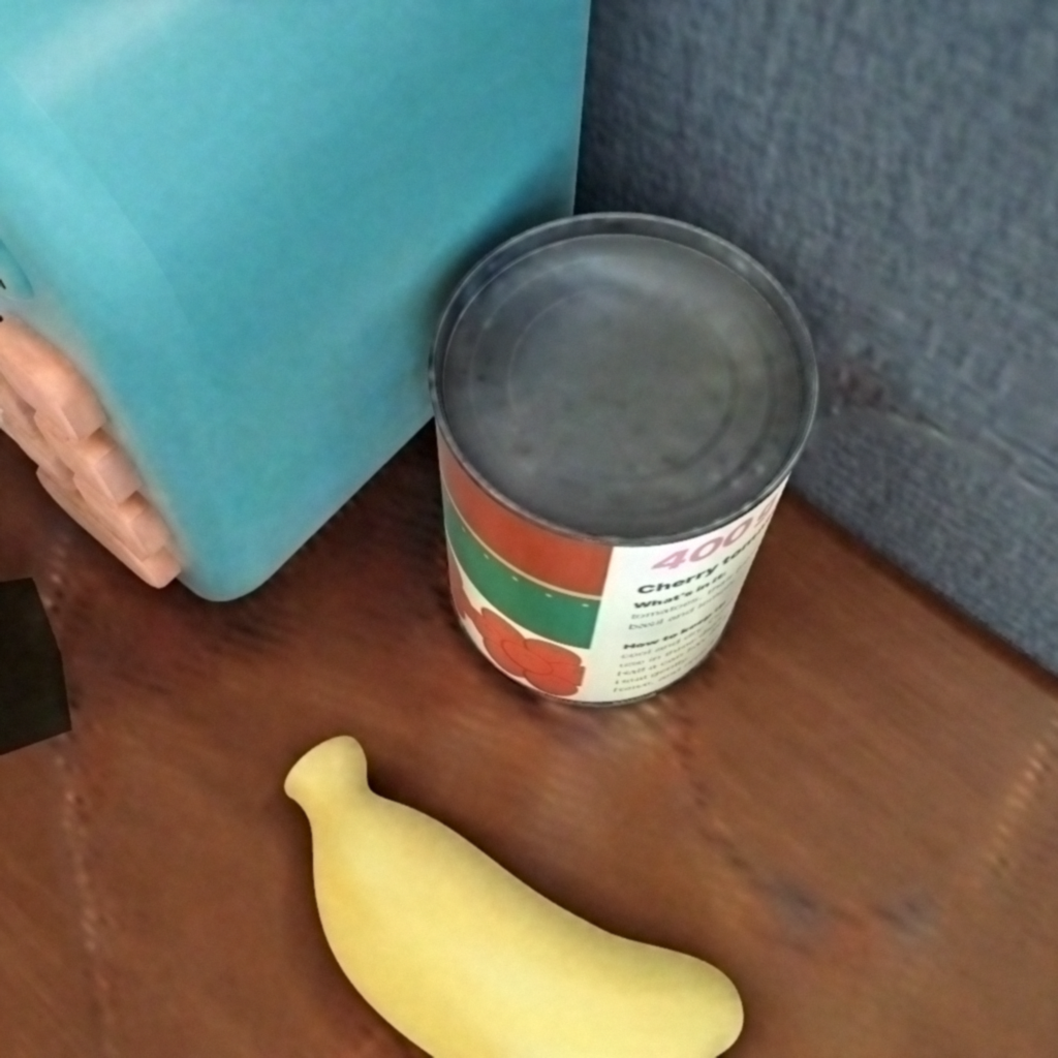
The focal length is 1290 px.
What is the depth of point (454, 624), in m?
0.281
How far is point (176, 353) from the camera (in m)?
0.181
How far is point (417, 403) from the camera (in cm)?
26.1
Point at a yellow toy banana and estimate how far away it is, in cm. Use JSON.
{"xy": [382, 880], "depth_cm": 23.0}
